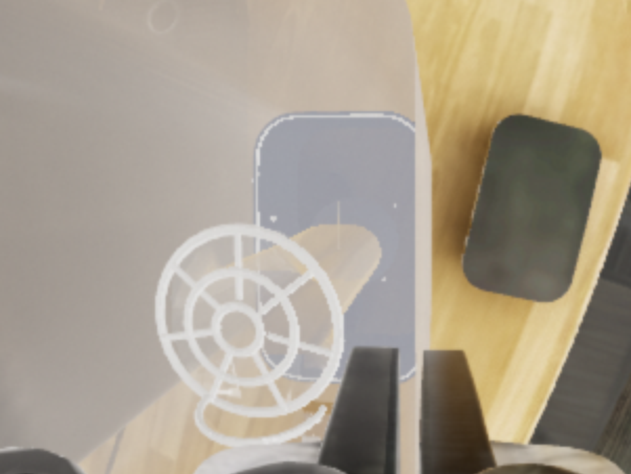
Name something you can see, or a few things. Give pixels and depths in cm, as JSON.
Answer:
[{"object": "water reservoir lid", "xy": [508, 256], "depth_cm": 33.7}]

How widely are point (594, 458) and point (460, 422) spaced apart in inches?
0.55

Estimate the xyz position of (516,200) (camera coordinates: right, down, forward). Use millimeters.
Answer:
(129, -22, 331)

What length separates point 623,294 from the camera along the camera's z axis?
1.029 m

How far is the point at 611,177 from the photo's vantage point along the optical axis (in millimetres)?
343

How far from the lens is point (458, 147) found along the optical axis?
364 millimetres

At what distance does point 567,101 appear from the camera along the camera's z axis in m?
0.343

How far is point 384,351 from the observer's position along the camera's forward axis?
75 mm

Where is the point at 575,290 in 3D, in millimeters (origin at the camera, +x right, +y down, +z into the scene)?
(184, 43, 358)

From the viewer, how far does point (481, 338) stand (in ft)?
1.235

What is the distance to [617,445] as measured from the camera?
42.11 inches

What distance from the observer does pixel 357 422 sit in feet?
0.174
